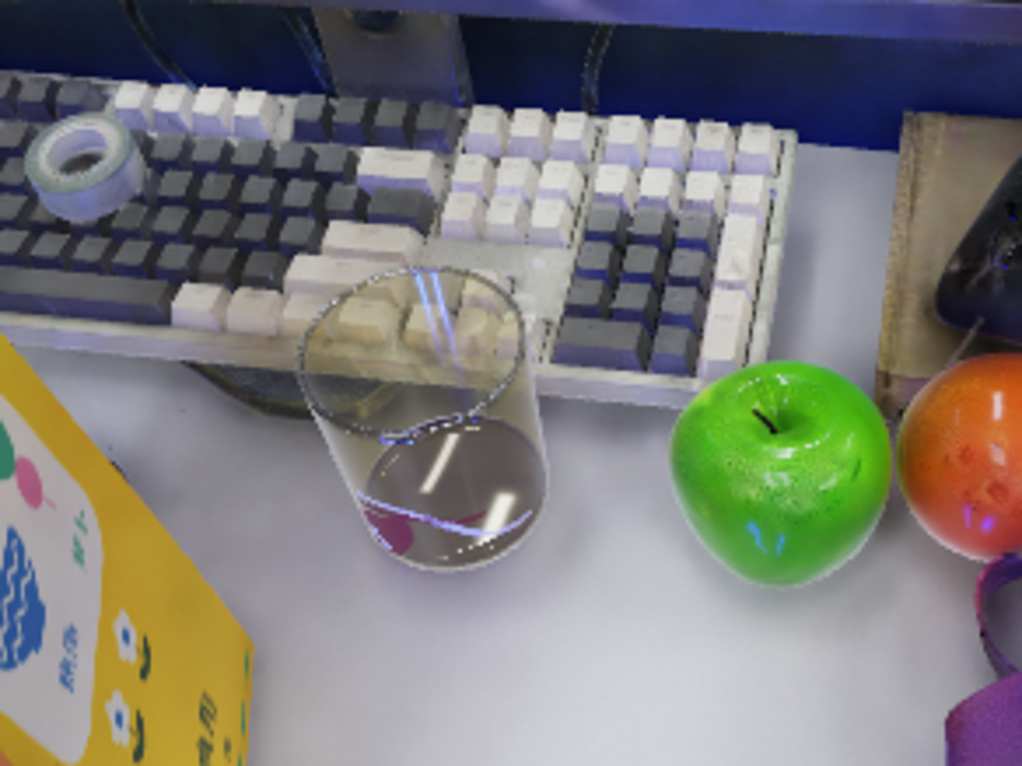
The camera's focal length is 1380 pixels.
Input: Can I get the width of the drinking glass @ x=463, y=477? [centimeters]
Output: My estimate is 7.6cm.
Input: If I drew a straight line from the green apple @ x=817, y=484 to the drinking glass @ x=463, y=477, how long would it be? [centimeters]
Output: Approximately 12.2cm.
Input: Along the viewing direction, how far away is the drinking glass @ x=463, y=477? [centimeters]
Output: Its depth is about 47.8cm.
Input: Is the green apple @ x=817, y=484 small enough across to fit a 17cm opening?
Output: yes
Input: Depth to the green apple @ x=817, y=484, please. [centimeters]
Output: 46.7cm from the camera.
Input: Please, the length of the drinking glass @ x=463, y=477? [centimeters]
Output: Estimated 11.3cm.
